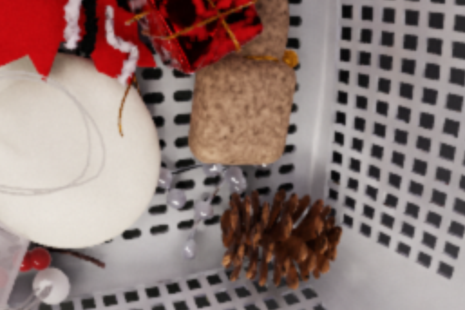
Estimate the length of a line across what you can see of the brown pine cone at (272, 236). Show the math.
Physical size ≈ 5.4 cm
Endpoints: (222, 231), (337, 244)
Apparent size = √((337 − 222)² + (244 − 231)²) = 116 px
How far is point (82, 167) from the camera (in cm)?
15.9
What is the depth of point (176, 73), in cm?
18.7
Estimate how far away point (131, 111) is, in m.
0.16
